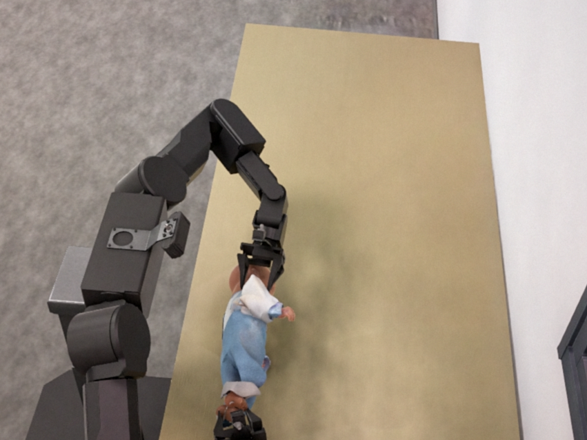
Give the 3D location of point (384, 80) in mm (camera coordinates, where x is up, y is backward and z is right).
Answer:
(471, -2764, 307)

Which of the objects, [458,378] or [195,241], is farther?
[195,241]

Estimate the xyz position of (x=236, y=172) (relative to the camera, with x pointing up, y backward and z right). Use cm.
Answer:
(12.0, -205.0, -14.1)

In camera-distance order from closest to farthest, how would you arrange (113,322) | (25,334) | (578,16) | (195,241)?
(113,322) → (578,16) → (25,334) → (195,241)

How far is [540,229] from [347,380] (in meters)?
0.570

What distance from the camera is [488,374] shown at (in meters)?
1.957

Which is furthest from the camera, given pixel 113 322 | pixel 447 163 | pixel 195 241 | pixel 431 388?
pixel 195 241

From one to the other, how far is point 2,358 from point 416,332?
60.63 inches

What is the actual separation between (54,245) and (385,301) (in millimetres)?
1601

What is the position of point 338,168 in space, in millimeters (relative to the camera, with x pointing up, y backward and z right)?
(154, -2449, 134)

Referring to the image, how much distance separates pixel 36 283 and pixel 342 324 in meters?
1.480

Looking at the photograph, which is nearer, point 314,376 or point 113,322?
point 113,322

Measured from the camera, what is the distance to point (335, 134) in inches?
100.77

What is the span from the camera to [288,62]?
281.5cm

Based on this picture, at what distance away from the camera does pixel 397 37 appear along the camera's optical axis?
2945 millimetres

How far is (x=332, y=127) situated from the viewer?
258.2 cm

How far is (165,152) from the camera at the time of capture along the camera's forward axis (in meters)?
1.852

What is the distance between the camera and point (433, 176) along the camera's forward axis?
2441 millimetres

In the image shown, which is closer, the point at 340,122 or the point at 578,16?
the point at 578,16

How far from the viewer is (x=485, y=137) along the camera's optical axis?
257.4 centimetres

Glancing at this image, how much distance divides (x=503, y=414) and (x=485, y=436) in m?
0.077

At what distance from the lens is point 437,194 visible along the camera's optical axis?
7.827 feet

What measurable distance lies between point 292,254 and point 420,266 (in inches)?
13.63
